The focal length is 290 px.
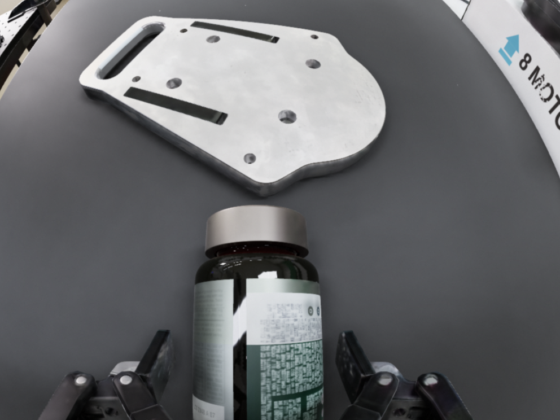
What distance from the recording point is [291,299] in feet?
0.39

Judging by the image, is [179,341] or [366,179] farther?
[366,179]

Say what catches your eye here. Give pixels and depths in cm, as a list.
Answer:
- metal plate (268, 138): 19.9 cm

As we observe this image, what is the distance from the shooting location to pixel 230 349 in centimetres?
10.7

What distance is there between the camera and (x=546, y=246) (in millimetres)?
205

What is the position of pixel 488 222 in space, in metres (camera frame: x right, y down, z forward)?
(0.181, 0.014, 0.210)

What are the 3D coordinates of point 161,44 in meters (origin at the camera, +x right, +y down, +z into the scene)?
(-0.114, -0.162, 0.237)

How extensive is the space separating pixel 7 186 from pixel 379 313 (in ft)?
1.08

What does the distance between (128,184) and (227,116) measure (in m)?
0.09

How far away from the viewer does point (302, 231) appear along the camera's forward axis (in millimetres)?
144

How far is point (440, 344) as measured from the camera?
0.17 meters

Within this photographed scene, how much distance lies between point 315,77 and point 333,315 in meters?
0.19

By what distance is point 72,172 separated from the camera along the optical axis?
0.648 ft

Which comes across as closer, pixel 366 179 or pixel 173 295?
pixel 173 295

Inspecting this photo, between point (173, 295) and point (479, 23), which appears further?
point (479, 23)

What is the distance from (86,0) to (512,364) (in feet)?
2.35

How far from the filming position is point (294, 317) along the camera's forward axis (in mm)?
116

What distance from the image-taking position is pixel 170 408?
14.2cm
